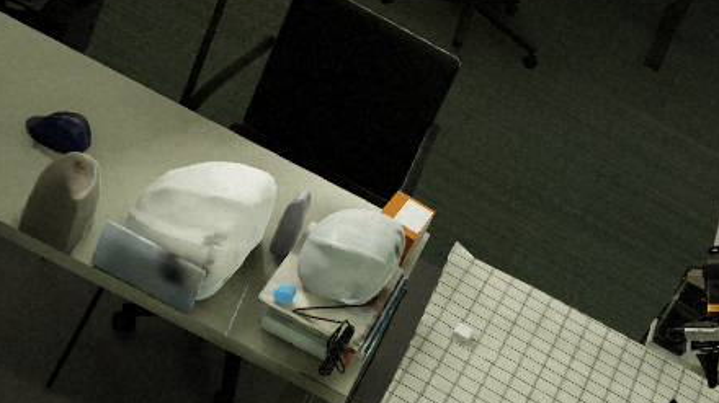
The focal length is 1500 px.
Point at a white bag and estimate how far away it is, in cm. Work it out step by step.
Pixel: (224, 208)
Edges: (168, 173), (248, 252)
Apparent size = sqrt((248 - 168)^2 + (252 - 173)^2) = 112 px
Actual size: about 21.6 cm
Depth = focal length * actual size / apparent size = 1500 * 21.6 / 112 = 289.3 cm
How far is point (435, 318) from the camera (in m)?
3.051
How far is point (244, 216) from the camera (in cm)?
273.6
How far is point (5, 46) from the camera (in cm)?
310.3
